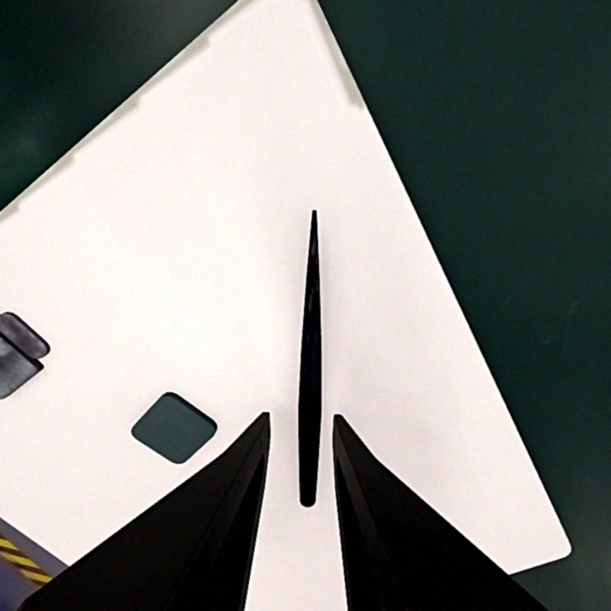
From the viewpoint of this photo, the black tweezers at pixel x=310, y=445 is 0.116 m away.
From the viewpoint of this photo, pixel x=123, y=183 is 0.090 m away.
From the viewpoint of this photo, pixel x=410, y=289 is 0.100 m away.
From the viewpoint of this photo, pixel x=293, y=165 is 0.087 m away.
